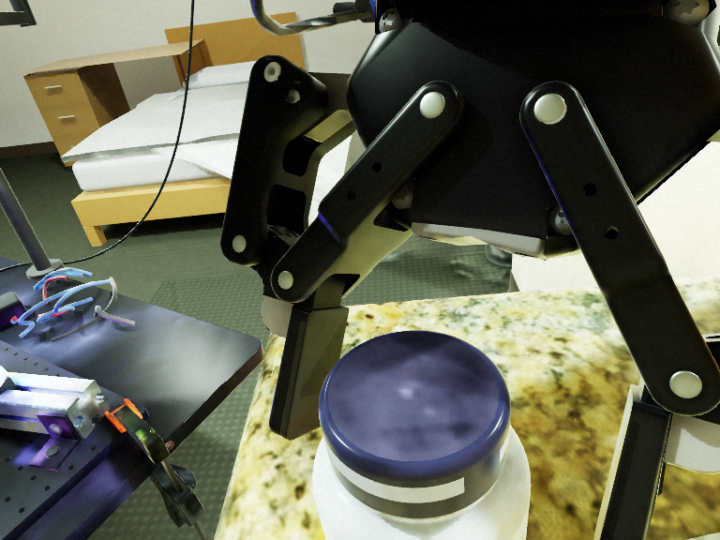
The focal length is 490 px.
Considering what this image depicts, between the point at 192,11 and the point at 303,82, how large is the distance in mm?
800

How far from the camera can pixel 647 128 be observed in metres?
0.094

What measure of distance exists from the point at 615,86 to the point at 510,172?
2.5 centimetres

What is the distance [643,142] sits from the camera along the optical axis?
94mm

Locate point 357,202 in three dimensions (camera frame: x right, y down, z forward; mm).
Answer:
(-1, -16, 116)

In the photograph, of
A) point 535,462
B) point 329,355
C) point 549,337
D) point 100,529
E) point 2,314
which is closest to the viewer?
point 329,355

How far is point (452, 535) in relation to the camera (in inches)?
3.74

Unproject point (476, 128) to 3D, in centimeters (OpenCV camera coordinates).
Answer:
(2.6, -3.2, 10.9)

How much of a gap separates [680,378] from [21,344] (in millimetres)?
835

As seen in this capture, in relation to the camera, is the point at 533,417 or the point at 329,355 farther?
the point at 533,417

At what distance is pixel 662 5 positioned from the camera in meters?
0.094

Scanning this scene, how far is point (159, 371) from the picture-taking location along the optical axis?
0.621 m

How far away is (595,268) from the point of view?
9.2cm

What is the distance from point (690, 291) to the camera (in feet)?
0.914

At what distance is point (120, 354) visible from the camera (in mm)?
661

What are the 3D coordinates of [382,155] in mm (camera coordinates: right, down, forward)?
(5, -27, 113)

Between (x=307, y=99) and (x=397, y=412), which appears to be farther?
(x=307, y=99)

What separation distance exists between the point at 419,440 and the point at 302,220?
85mm

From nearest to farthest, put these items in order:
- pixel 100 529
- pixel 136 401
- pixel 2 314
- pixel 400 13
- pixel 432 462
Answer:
pixel 432 462, pixel 400 13, pixel 136 401, pixel 2 314, pixel 100 529

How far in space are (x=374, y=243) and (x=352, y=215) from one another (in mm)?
18

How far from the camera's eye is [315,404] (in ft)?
0.470

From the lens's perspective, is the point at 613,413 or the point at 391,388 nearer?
the point at 391,388

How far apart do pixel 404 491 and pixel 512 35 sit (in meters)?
0.096
